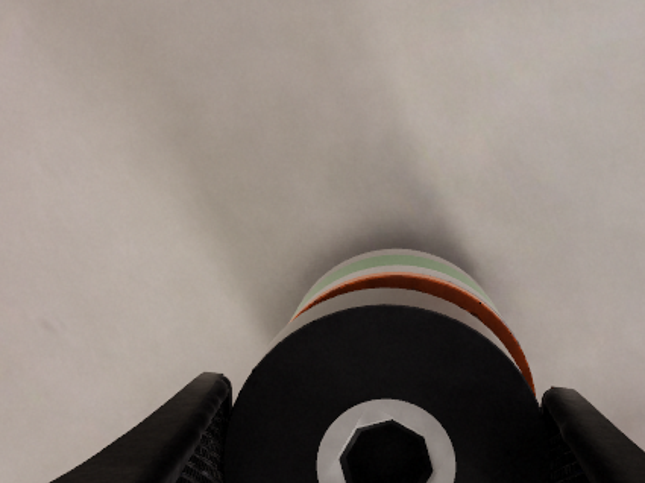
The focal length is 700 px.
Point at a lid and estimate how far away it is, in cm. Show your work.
Location: (402, 426)
Opposite edges: (224, 438), (547, 438)
Size in pixels = 547 − 224 = 323 px
Real size ≈ 5.1 cm
Depth = focal length × real size / size in pixels = 700 × 5.1 / 323 = 11.1 cm
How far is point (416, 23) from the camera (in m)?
0.16
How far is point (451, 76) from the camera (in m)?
0.16
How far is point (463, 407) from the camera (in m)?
0.11
